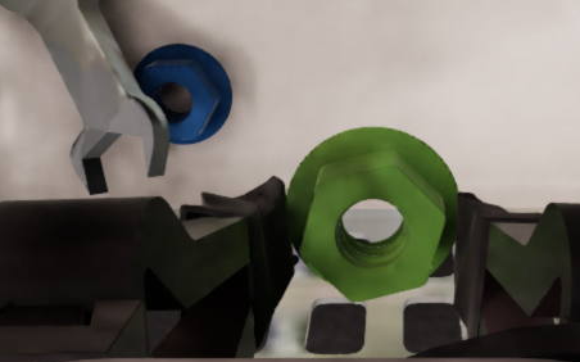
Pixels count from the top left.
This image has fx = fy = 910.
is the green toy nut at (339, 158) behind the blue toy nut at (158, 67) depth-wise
nope
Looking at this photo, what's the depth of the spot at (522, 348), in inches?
2.4 in
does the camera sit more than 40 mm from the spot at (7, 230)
yep
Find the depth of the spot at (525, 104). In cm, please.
28.5 cm
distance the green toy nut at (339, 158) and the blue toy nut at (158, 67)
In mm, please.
128 mm
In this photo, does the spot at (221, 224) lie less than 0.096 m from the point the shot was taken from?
nope
